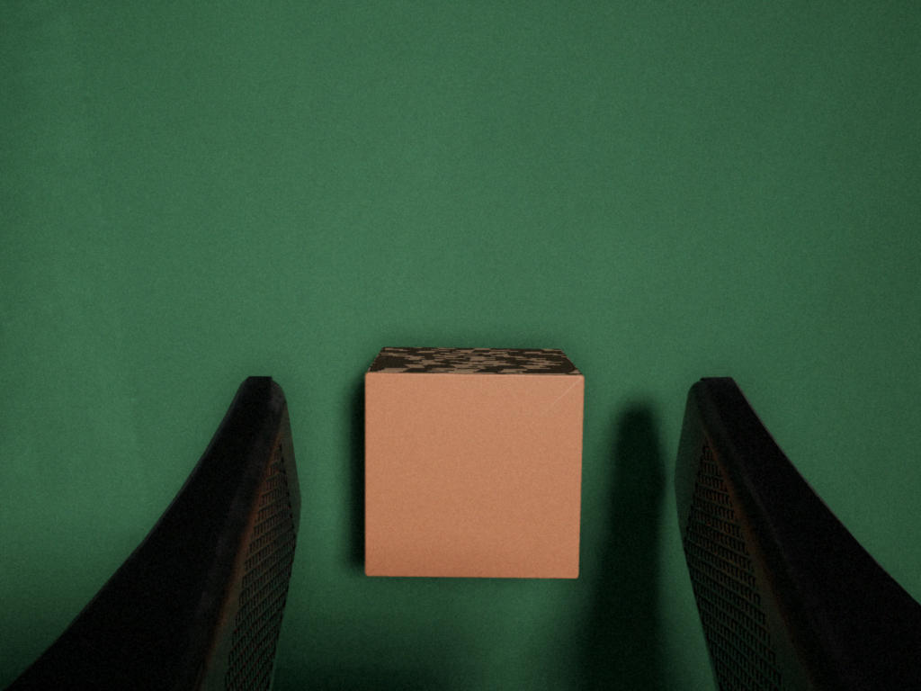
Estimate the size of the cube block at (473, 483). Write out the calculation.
Physical span ≈ 3.7 cm
Endpoints: (472, 577), (475, 348)
Apparent span = √((475 − 472)² + (577 − 348)²) = 229 px
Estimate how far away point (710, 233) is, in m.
0.158
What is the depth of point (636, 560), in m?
0.165
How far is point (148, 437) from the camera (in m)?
0.162
